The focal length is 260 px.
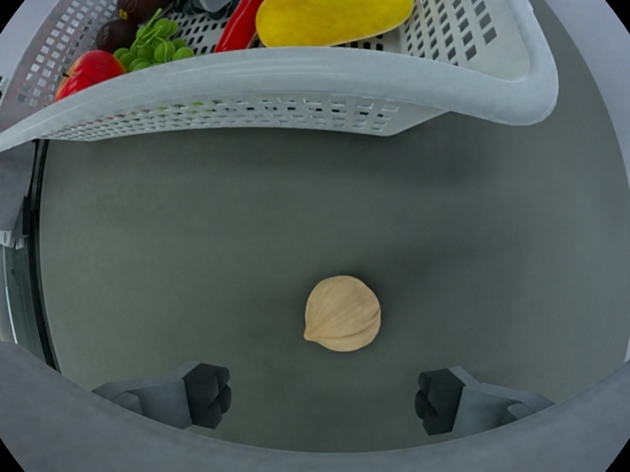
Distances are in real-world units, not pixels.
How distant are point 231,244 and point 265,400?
0.113m

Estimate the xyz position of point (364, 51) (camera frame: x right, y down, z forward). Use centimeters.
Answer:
(1.1, -4.2, 4.8)

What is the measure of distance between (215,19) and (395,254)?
0.809ft

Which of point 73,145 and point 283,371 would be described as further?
point 73,145

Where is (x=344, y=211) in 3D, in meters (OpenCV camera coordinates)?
(0.018, -0.015, 0.157)

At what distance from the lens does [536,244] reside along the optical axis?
14.6 centimetres

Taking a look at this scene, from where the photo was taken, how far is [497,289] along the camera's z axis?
0.147 metres

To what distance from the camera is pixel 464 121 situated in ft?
0.506

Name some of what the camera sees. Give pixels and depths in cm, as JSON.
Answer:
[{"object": "white plastic basket", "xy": [517, 51], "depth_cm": 5.3}, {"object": "fake onion", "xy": [350, 322], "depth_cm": 11.4}]

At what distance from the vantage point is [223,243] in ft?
0.530

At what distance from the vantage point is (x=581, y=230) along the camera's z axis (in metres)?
0.142

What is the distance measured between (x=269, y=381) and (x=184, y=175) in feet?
0.515

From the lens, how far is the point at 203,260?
0.532 ft

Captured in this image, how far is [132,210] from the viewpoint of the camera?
0.552ft

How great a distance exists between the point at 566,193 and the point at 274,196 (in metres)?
0.243

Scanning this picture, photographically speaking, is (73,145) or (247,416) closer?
(247,416)

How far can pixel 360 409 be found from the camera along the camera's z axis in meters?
0.150
